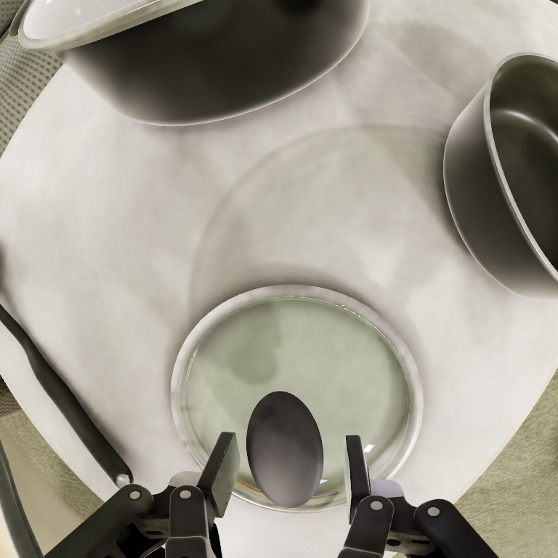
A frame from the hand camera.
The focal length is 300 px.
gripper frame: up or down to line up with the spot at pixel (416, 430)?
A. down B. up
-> A
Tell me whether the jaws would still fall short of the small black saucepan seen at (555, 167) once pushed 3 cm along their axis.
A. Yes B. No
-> A
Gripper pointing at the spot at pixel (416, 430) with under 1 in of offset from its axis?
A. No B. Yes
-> A
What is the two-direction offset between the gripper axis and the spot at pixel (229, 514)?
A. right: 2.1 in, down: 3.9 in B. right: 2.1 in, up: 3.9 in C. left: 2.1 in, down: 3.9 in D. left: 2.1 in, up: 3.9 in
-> C
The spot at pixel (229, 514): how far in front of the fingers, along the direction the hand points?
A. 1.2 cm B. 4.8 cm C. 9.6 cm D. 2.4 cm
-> D
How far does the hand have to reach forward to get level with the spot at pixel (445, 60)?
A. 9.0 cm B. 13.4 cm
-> A
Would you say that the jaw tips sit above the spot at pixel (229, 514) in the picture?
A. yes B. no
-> A
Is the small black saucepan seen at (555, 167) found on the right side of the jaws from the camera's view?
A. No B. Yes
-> B
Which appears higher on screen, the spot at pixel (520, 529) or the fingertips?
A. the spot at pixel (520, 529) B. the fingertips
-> B
